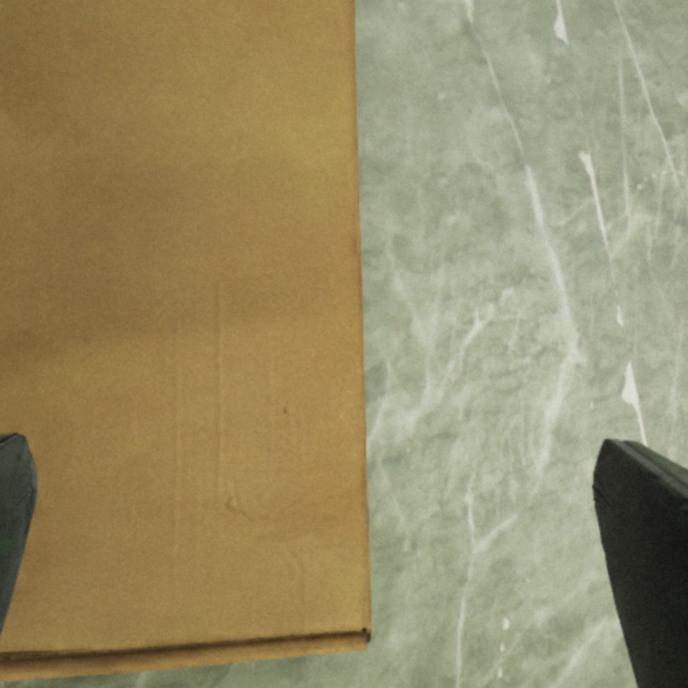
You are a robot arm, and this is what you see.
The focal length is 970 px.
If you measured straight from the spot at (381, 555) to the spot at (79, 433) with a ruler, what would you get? 16.0 centimeters.
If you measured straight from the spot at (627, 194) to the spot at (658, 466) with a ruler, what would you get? 41.2 centimeters.
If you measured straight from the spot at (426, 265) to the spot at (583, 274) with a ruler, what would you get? 9.2 centimeters.
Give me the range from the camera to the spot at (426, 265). 45.4 centimeters.
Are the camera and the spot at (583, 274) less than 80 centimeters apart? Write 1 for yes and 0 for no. 1
